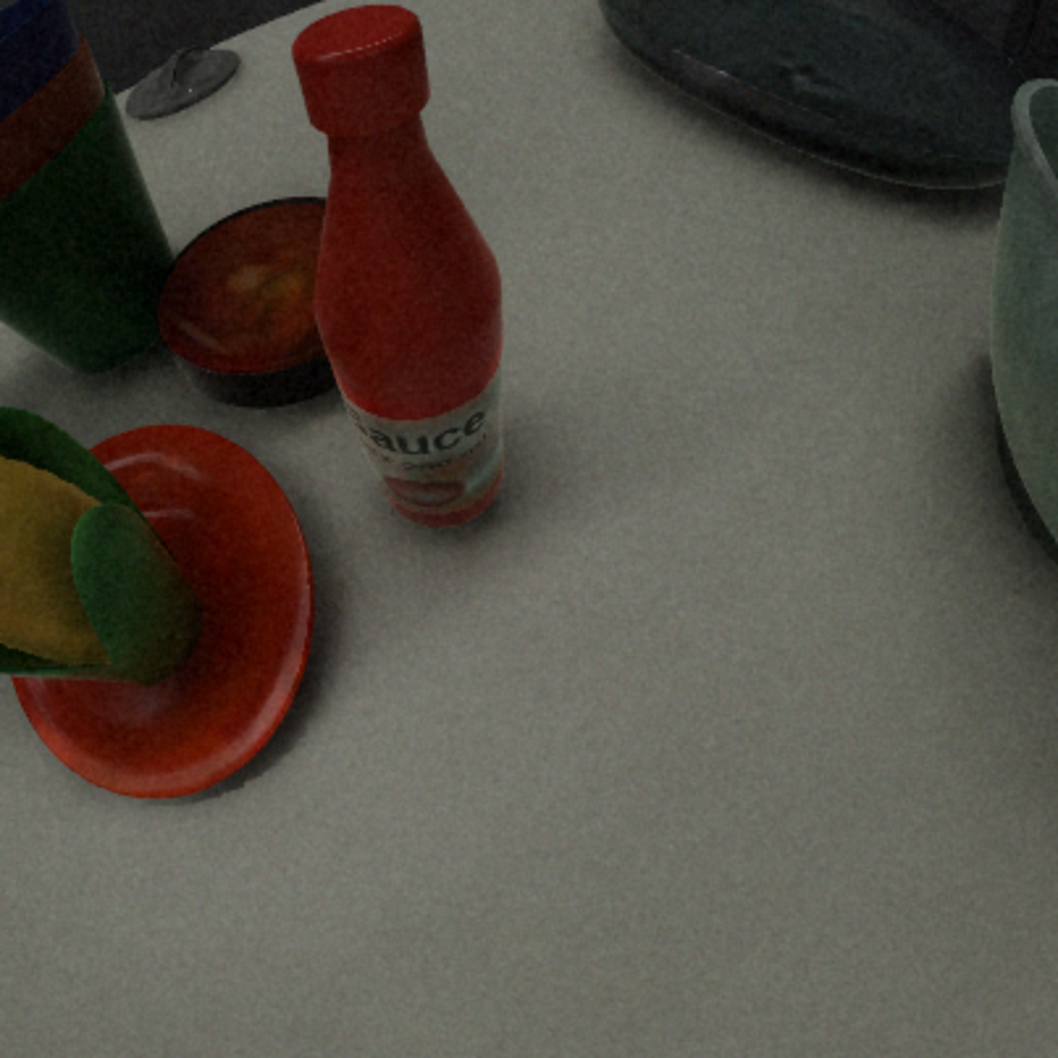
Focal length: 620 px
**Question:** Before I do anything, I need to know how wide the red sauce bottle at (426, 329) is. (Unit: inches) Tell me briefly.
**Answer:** 1.1 inches wide.

